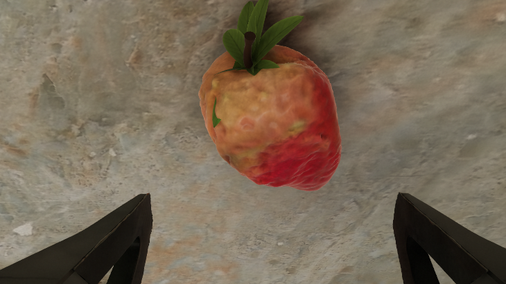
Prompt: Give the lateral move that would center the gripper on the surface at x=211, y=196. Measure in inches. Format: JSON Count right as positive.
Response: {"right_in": -1.2}

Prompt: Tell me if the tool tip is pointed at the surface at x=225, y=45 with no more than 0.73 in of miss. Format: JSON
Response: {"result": false}

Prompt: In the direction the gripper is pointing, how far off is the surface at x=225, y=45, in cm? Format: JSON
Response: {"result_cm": 4.9}

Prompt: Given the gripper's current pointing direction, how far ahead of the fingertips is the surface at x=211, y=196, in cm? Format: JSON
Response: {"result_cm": 8.1}

